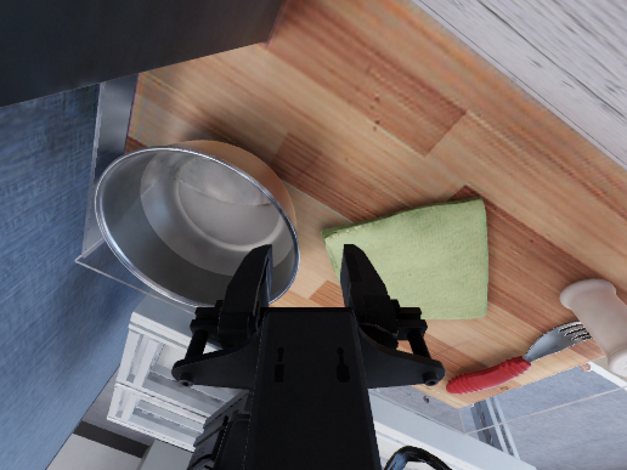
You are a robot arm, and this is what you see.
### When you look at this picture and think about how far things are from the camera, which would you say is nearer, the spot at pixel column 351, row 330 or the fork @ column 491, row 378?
spot at pixel column 351, row 330

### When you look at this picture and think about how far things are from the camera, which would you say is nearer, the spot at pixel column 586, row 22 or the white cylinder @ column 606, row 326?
spot at pixel column 586, row 22

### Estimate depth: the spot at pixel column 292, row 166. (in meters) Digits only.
0.175

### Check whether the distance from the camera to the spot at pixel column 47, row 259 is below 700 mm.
yes

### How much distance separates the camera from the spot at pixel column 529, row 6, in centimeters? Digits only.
5.5

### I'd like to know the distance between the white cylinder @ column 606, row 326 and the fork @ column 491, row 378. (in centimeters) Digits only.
11.1

